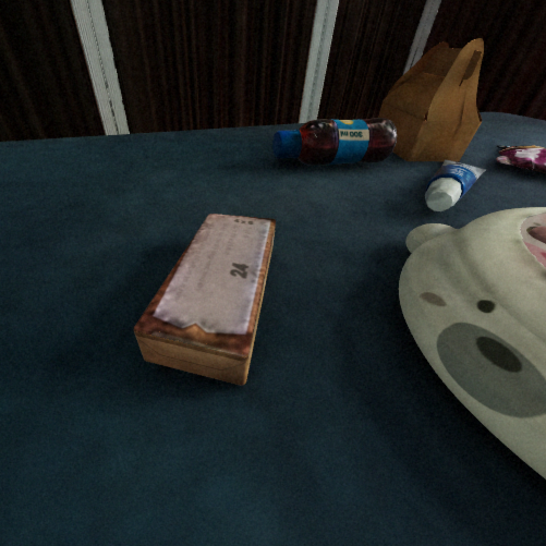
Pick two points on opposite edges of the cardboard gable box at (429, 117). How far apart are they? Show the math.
Real span ≈ 16.5 cm
Edge pixels: (428, 161), (432, 48)
Span in pixels = √((432 − 428)² + (161 − 48)²) = 113 px
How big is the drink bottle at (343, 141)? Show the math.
Real span ≈ 12.6 cm
Edge pixels: (302, 142), (396, 140)
Span in pixels = √((396 − 302)² + (142 − 140)²) = 94 px
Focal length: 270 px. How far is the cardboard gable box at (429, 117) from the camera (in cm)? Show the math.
Distance = focal length × real span ÷ span in pixels = 270 × 16.5 ÷ 113 = 39.4 cm
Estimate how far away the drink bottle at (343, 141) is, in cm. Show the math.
Distance = focal length × real span ÷ span in pixels = 270 × 12.6 ÷ 94 = 36.2 cm
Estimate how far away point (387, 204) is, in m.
0.294
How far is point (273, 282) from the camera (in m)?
0.194
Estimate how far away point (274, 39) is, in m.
0.679
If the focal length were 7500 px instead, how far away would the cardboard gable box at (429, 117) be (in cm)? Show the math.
Distance = focal length × real span ÷ span in pixels = 7500 × 16.5 ÷ 113 = 1095.1 cm
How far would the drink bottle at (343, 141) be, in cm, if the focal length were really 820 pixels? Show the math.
Distance = focal length × real span ÷ span in pixels = 820 × 12.6 ÷ 94 = 109.9 cm
